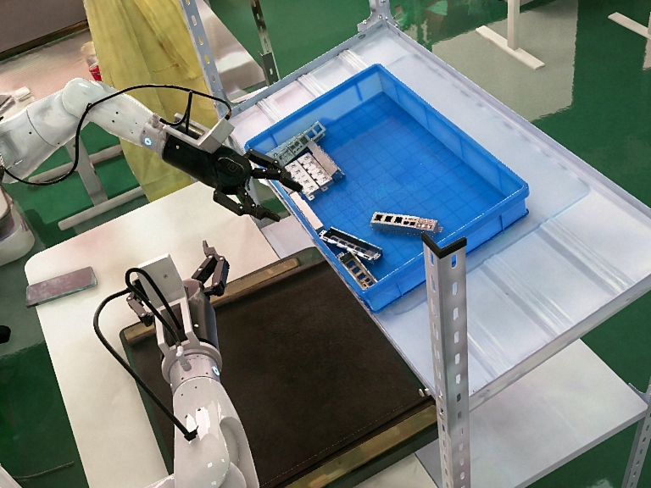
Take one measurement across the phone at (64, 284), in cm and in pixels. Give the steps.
Actual span ≈ 18.2 cm
Endpoints: (25, 298), (94, 275)
Apparent span = √((94 - 25)² + (298 - 275)²) = 73 px
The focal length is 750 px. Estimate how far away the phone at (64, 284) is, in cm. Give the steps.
Distance from the camera = focal length × actual span / apparent span = 750 × 18.2 / 73 = 187.0 cm
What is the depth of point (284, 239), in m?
2.031
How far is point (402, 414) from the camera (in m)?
1.455
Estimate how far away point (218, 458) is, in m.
0.781
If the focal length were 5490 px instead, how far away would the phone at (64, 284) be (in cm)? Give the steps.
Distance from the camera = focal length × actual span / apparent span = 5490 × 18.2 / 73 = 1368.7 cm
